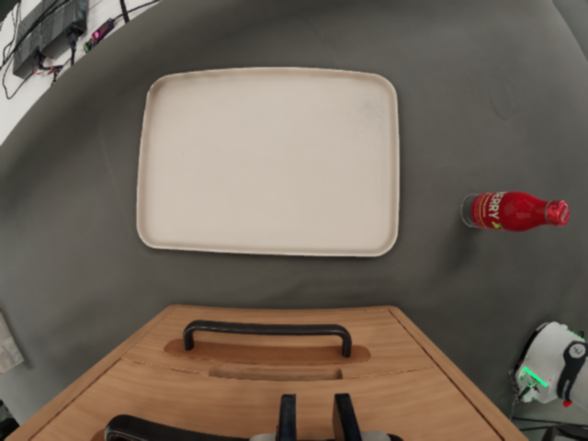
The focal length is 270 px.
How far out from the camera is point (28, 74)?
0.363 meters

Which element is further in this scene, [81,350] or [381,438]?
[81,350]

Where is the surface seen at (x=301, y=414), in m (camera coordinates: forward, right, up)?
(0.156, 0.006, -0.139)

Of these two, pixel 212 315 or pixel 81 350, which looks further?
pixel 81 350

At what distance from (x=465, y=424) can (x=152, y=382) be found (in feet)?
0.804

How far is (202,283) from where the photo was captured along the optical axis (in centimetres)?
36.9

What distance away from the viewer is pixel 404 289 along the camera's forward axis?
370 millimetres

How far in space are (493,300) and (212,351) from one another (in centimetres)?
46.1

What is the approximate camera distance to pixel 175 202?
36.0 centimetres

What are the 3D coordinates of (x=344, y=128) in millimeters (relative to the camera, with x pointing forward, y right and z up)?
(355, 72, 130)

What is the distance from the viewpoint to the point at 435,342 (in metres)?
0.375

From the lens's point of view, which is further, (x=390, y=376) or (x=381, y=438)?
(x=390, y=376)

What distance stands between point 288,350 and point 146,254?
10.40 inches

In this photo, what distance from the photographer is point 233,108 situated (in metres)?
0.354

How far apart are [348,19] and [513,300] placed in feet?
1.921

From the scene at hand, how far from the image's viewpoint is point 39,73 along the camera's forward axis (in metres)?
0.360

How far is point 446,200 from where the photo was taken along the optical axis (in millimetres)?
363
